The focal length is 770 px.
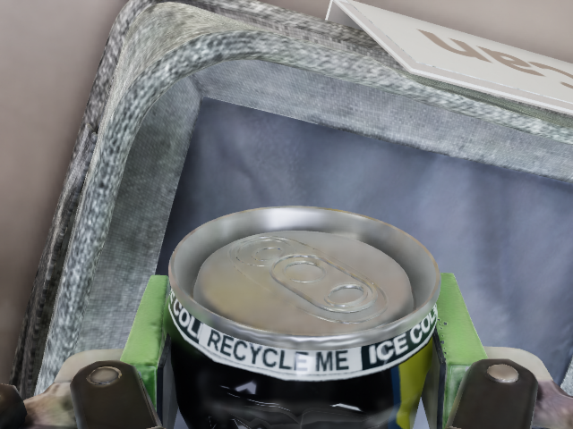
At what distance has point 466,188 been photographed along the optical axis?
1.060 feet

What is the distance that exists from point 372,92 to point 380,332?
0.165 meters

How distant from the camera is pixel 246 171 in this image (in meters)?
0.293

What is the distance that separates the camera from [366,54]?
292mm

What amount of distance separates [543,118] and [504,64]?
3.0 centimetres

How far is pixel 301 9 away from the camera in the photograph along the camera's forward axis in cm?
28.4

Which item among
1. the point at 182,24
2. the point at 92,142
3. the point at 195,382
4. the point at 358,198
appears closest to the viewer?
the point at 195,382

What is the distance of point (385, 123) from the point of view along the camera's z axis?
0.290m

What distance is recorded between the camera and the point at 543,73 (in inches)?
10.86

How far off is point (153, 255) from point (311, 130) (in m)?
0.076

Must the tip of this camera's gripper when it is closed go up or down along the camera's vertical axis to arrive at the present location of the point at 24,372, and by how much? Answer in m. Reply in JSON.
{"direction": "down", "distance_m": 0.037}

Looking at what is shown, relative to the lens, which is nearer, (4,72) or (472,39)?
(4,72)

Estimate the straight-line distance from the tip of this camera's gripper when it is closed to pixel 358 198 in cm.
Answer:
13.5

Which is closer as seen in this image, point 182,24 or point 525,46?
point 182,24

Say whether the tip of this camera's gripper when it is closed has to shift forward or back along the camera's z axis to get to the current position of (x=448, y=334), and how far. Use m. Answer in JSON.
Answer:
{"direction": "back", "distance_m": 0.034}

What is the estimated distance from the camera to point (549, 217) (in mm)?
339

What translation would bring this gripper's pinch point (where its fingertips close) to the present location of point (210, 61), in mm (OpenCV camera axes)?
(-21, -58, 5)

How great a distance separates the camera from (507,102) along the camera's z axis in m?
0.291

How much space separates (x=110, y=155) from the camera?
18.7cm

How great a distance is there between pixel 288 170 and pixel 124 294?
0.254 ft

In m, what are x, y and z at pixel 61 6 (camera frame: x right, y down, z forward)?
(-0.076, -0.070, 0.260)

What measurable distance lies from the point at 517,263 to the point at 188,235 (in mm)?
219

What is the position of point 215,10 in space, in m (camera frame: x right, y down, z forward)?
(-0.025, -0.072, 0.271)

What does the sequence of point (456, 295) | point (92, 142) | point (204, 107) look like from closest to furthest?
1. point (456, 295)
2. point (92, 142)
3. point (204, 107)

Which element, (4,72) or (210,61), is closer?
(210,61)

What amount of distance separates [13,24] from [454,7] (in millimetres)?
162

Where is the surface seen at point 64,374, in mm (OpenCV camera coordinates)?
(-41, 29, 142)
